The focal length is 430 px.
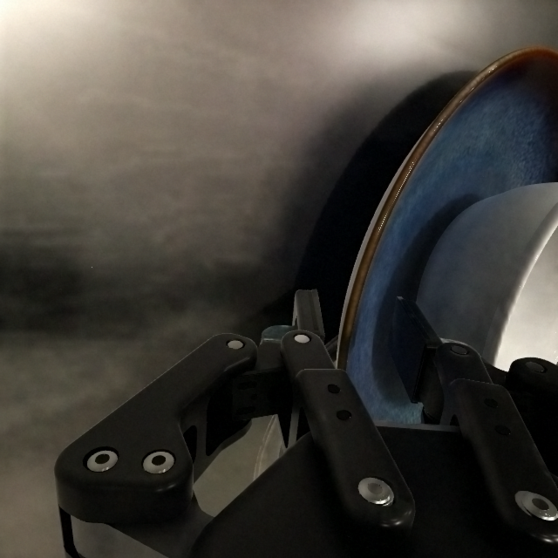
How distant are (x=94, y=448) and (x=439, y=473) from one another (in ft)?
0.212

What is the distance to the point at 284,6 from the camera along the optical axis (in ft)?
0.407

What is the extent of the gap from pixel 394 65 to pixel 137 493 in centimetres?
16.2

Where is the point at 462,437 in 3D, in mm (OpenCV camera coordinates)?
(39, 34, 93)

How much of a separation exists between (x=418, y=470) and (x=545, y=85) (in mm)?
203

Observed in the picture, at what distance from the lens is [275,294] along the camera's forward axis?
0.533 ft

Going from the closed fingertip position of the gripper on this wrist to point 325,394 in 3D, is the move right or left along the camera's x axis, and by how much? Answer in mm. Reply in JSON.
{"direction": "left", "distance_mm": 19}

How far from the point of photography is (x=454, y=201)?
0.707ft

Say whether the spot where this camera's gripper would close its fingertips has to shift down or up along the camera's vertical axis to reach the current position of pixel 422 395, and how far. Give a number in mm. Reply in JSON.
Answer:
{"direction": "down", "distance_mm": 21}

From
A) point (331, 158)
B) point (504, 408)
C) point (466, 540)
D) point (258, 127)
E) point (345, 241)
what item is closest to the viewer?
point (466, 540)

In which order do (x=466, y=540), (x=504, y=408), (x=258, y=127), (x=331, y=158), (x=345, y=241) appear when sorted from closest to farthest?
1. (x=466, y=540)
2. (x=504, y=408)
3. (x=258, y=127)
4. (x=331, y=158)
5. (x=345, y=241)

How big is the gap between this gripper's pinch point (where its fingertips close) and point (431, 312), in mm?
48

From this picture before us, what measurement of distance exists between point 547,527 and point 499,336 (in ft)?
0.361

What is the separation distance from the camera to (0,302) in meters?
0.099

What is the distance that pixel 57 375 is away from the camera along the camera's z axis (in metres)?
0.114

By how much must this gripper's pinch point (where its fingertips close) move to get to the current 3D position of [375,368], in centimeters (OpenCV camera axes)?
(1.9, 2.9, 4.6)

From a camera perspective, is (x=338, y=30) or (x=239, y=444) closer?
(x=338, y=30)

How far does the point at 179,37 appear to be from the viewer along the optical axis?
10.7 centimetres

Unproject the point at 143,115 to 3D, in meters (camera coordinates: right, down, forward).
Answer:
(-0.034, -0.041, 0.108)

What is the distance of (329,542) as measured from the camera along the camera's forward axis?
6.7cm

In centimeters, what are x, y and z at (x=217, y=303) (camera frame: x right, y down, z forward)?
(-2.0, 0.8, 14.5)

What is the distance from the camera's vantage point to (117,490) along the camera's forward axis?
0.072 m

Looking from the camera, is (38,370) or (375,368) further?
(375,368)

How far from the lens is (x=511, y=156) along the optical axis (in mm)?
236

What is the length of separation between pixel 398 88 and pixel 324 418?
0.137 meters

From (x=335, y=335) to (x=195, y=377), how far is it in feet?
0.354

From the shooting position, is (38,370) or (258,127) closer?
(38,370)
